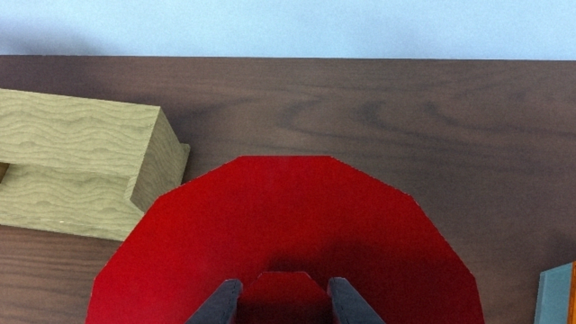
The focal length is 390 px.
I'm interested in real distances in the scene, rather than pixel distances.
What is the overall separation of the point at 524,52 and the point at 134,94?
494 mm

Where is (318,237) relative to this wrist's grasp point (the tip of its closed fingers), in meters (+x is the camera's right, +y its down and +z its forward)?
(0.010, -0.011, 0.021)

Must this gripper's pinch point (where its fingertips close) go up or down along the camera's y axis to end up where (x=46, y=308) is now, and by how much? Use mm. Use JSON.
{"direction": "down", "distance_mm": 106}

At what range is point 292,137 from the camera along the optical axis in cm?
45.5

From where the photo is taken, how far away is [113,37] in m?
0.498

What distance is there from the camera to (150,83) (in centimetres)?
49.0

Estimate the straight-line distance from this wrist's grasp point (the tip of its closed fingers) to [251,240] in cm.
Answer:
2.5

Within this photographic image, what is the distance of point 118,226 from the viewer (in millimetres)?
358

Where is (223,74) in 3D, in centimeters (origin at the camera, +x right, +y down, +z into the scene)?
(-8.1, -11.0, 49.5)

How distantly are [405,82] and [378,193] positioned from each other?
397 mm

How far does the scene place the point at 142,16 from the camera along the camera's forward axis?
0.466 meters

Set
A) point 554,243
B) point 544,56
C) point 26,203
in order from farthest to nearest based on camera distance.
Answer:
point 544,56, point 554,243, point 26,203

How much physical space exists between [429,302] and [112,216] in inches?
12.70

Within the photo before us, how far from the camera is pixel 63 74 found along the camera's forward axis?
0.497 meters

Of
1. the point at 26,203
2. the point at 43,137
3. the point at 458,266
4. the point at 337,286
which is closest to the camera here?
the point at 337,286

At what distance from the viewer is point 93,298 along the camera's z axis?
0.361 feet

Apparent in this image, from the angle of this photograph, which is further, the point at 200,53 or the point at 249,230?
the point at 200,53

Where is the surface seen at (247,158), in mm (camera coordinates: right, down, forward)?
(-13, -1, 130)

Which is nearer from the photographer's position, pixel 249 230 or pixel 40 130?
pixel 249 230

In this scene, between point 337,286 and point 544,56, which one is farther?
point 544,56

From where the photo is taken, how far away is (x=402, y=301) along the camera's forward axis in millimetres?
110

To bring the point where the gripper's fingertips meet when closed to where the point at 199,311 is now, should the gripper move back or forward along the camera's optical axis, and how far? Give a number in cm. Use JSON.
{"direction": "back", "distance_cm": 2.0}

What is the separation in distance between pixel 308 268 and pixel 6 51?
23.25 inches

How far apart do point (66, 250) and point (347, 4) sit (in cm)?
39.8

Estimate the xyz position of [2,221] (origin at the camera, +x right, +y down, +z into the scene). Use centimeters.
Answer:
(-29.1, 6.1, 40.2)

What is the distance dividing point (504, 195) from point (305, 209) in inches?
14.82

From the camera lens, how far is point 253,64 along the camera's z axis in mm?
502
